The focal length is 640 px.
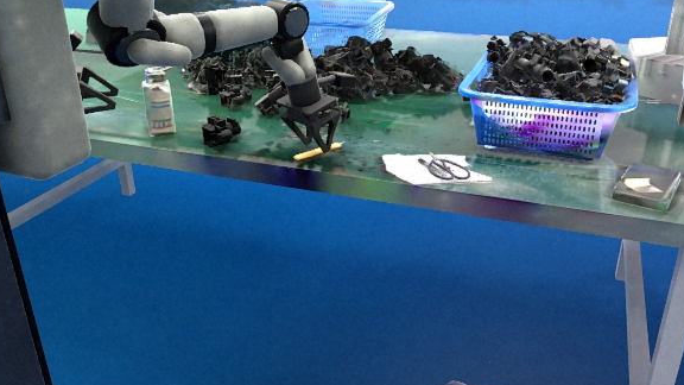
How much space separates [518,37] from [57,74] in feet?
3.206

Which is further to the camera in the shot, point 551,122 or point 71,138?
point 551,122

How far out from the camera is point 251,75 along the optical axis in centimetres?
158.0

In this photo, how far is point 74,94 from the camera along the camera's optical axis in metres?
0.767

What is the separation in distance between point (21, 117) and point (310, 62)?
1.700 ft

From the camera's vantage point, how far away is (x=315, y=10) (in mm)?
2084

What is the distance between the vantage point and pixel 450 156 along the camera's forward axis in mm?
1180

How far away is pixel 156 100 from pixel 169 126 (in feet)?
0.195

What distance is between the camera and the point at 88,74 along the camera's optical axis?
1305 mm

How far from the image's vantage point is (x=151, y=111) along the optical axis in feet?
4.172

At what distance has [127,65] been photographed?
34.97 inches

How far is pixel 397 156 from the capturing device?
1183mm

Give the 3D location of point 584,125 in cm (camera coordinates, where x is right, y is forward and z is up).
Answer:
(42.2, 110.9, 11.6)

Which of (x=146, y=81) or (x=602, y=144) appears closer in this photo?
(x=602, y=144)

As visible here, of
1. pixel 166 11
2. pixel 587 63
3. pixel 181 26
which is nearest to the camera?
pixel 181 26

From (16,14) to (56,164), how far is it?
0.175 metres

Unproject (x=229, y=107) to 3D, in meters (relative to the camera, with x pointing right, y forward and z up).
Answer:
(-0.253, 1.450, 0.192)
